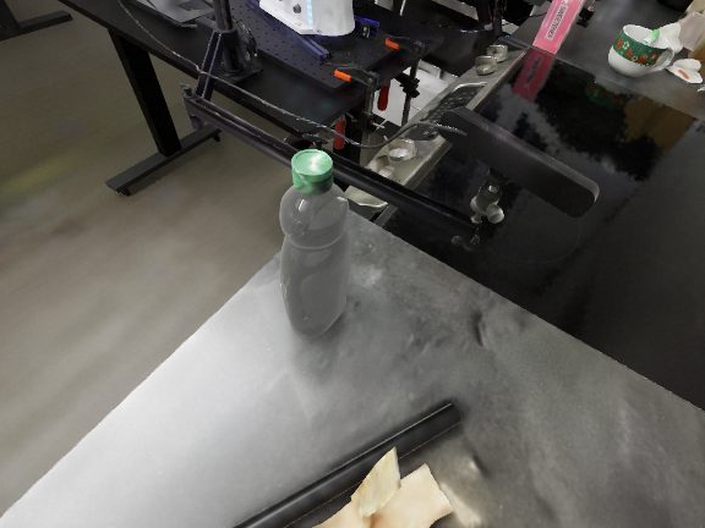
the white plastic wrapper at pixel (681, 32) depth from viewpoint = 102 centimeters
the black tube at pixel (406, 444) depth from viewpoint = 36 centimeters
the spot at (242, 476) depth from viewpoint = 36 centimeters
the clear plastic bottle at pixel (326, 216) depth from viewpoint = 30 centimeters
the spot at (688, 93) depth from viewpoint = 91 centimeters
